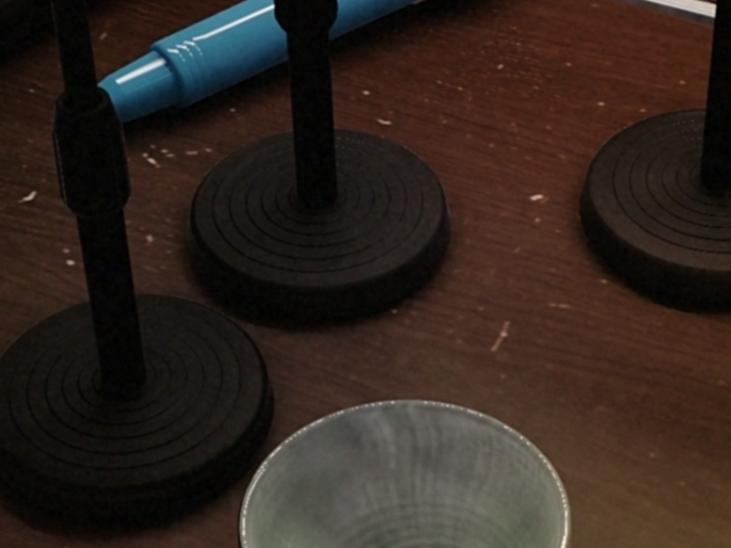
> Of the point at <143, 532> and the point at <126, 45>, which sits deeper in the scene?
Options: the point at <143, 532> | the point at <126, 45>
the point at <126, 45>
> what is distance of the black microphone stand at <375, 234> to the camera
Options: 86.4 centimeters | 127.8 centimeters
86.4 centimeters
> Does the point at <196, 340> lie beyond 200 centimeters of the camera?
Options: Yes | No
No
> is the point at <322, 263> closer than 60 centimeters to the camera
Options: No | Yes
No
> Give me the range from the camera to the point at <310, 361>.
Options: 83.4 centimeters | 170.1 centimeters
83.4 centimeters
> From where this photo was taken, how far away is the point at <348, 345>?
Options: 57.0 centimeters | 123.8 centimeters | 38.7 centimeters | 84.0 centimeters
84.0 centimeters
